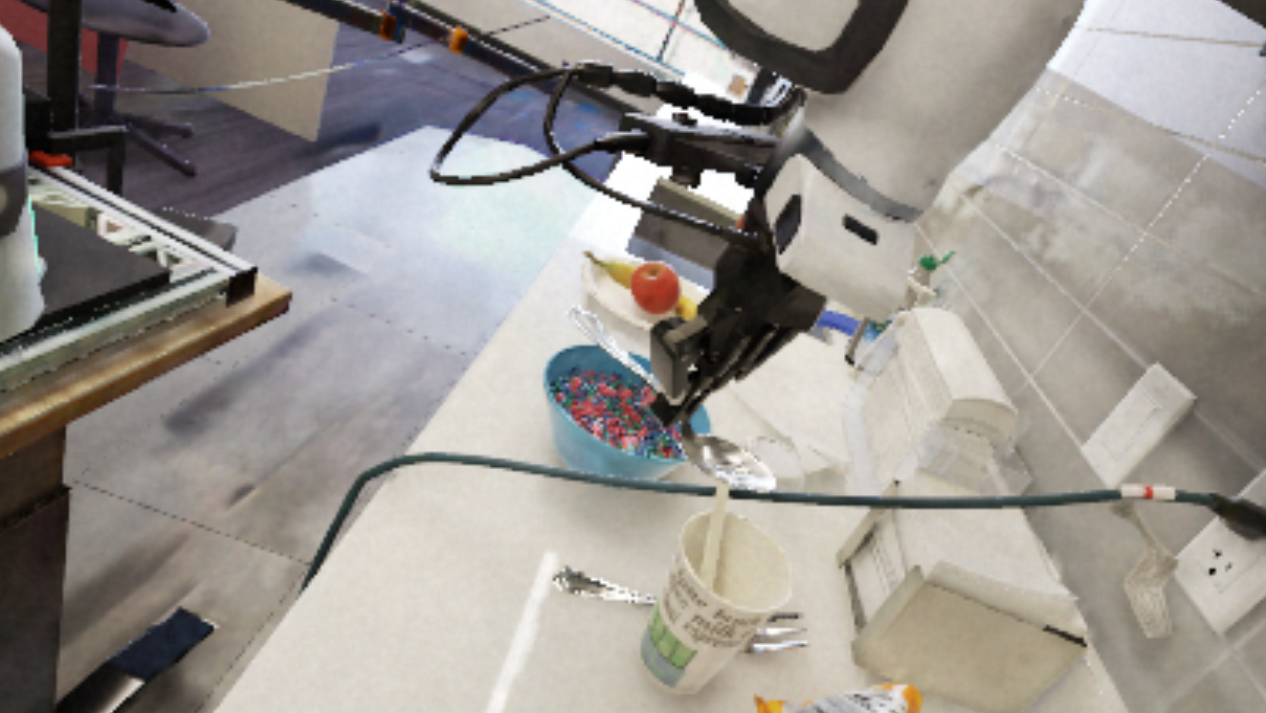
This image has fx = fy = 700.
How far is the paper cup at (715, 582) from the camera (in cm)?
51.0
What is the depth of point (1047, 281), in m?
0.912
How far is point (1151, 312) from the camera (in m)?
0.716
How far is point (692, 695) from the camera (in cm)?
52.0
